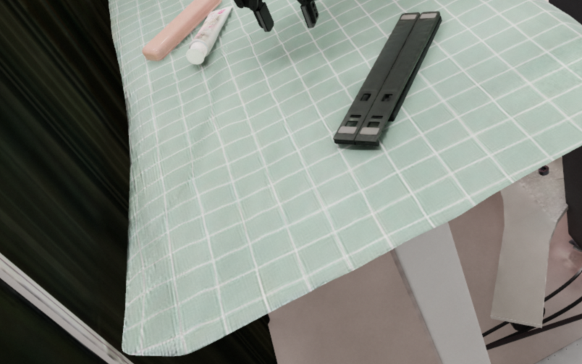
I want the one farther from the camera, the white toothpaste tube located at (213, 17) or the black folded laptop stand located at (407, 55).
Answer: white toothpaste tube
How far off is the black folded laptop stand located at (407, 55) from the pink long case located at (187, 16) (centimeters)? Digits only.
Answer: 49.8
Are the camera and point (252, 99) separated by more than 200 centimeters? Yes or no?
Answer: no
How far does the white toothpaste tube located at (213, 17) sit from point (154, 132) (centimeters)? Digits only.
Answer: 29.1
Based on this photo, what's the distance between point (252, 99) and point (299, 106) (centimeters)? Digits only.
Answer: 9.1
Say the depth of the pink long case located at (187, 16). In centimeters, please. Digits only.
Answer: 110.7
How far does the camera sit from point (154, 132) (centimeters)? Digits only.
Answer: 91.1
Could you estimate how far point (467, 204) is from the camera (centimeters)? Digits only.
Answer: 59.8
